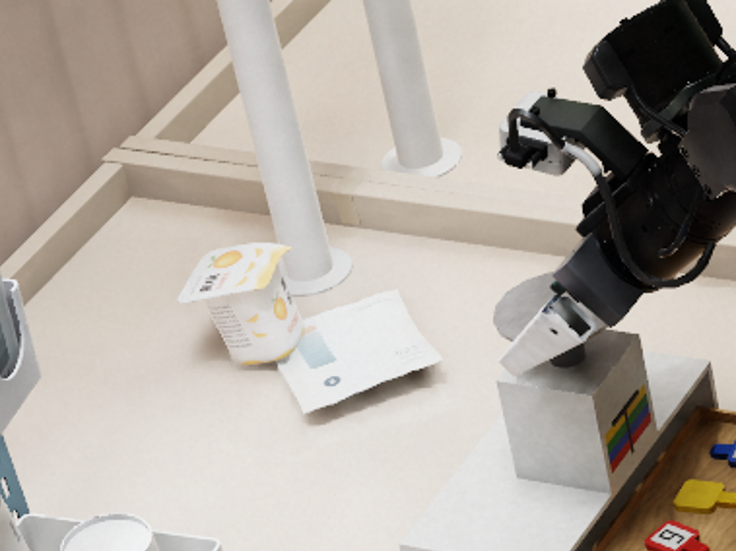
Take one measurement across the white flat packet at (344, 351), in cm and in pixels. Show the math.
Real span ≈ 9.2 cm
Endpoints: (283, 375), (414, 324)
Span in the image = √((414 − 283)² + (375 − 324)²) = 141 px
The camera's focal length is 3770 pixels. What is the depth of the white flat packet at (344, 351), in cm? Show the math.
Distance from the camera = focal length × real span / span in the image = 3770 × 9.2 / 141 = 246.0 cm
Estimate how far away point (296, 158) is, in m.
2.499
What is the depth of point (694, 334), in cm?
243.0
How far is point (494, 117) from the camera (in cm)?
270.0
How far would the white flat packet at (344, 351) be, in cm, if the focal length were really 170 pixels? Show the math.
Distance from the camera = focal length × real span / span in the image = 170 × 9.2 / 141 = 11.1 cm
